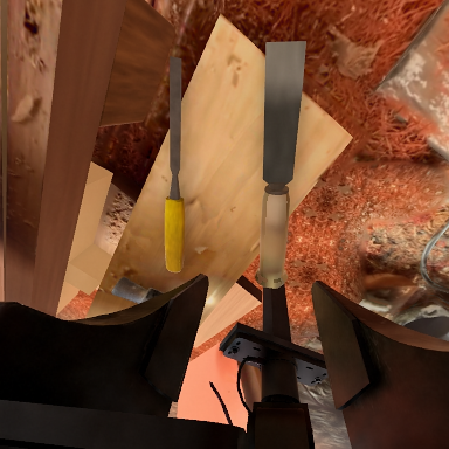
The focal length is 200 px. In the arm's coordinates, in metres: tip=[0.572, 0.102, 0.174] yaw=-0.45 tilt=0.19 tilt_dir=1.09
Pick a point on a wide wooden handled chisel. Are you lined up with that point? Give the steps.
Wide wooden handled chisel: at (275, 208)
Going straight down, the gripper lands at: (260, 202)
Error right in the picture ≈ 0.016 m
Error up in the picture ≈ 0.006 m (measured in the arm's xy plane; from this camera angle, the point appears below the landing spot)
Picture right, in the arm's axes = (cos(yaw), sin(yaw)) = (cos(-0.45), sin(-0.45)) = (0.900, -0.435)
Picture up, in the arm's axes = (-sin(yaw), cos(yaw)) = (0.435, 0.900)
Move = error right · picture right + error up · picture up = 0.016 · (0.900, -0.435) + 0.006 · (0.435, 0.900) = (0.017, -0.002) m
Target = tip + move = (0.572, 0.102) + (0.017, -0.002) = (0.589, 0.100) m
Distance to move = √(0.017² + (-0.002)²) = 0.017 m
Lined up (within 0.02 m)? 0.017 < 0.02, so yes
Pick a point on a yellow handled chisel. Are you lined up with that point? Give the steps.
Yellow handled chisel: at (171, 207)
Going straight down, the gripper lands at: (260, 202)
Error right in the picture ≈ -0.102 m
Error up in the picture ≈ -0.002 m
Picture right, in the arm's axes = (cos(yaw), sin(yaw)) = (cos(-0.45), sin(-0.45)) = (0.900, -0.435)
Picture up, in the arm's axes = (-sin(yaw), cos(yaw)) = (0.435, 0.900)
Move = error right · picture right + error up · picture up = -0.102 · (0.900, -0.435) + (-0.002) · (0.435, 0.900) = (-0.093, 0.043) m
Target = tip + move = (0.572, 0.102) + (-0.093, 0.043) = (0.479, 0.145) m
Distance to move = √((-0.093)² + 0.043²) = 0.102 m
Lined up (within 0.02 m)? 0.102 ≥ 0.02, so no
